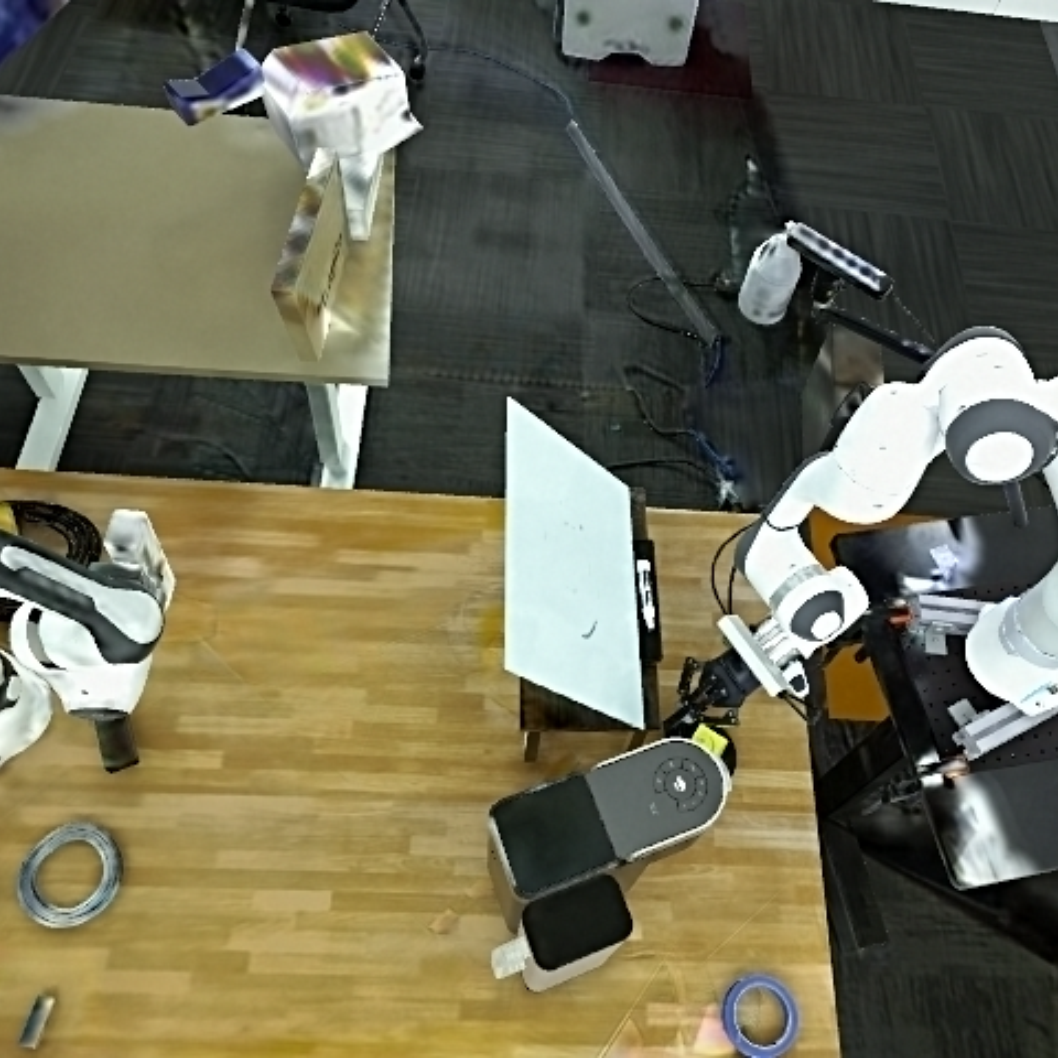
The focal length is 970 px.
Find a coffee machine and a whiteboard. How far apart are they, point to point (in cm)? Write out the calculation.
Coffee machine: at (695, 783), depth ≈ 120.9 cm
Whiteboard: at (563, 508), depth ≈ 135.3 cm
Gap across the image ≈ 38.6 cm
Depth gap = 135.3 − 120.9 = 14.4 cm
Total distance = √(gap across the image² + depth gap²) = √(38.6² + 14.4²) = 41.2 cm
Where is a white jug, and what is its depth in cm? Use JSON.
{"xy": [779, 278], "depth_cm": 285.8}
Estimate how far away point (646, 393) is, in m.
2.843
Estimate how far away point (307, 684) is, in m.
1.541
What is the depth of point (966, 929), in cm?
217.3
